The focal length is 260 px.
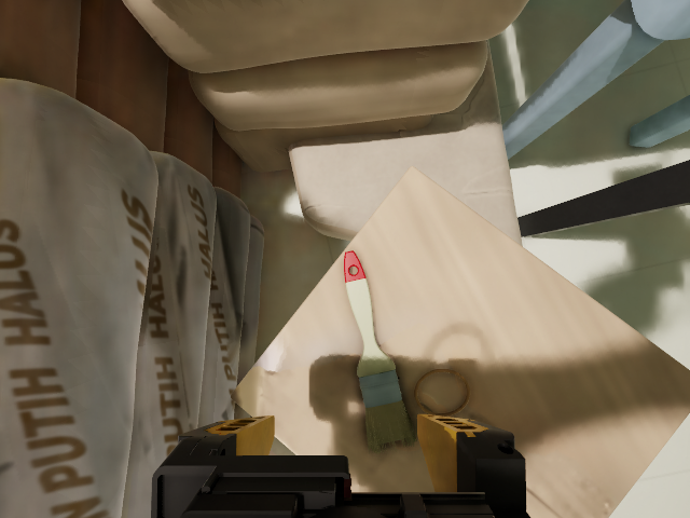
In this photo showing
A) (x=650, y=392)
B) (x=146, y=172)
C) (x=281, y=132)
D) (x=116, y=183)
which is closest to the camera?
(x=116, y=183)

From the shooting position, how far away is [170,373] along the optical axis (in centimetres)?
26.7

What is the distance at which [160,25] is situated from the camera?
227mm

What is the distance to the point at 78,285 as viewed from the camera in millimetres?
168

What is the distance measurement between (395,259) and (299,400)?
0.17m

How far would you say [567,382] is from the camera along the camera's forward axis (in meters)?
0.26

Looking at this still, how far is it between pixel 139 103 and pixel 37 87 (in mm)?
166

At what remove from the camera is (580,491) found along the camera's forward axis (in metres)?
0.25

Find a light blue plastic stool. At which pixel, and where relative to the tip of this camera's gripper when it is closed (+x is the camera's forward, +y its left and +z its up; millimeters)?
(643,30), offset (64, -271, 320)

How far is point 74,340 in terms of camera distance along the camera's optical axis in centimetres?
16.8

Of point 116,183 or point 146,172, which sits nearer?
point 116,183

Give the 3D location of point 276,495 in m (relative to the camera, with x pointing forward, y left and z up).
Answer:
(0.084, 0.022, -0.075)

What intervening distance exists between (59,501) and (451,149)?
551 mm

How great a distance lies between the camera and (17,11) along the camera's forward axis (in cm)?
19.2

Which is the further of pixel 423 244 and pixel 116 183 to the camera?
pixel 423 244

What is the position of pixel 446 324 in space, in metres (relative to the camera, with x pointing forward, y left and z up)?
(0.264, -0.102, -0.066)

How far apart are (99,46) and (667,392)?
0.65 meters

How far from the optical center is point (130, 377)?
21.7 centimetres

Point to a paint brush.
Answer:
(384, 386)
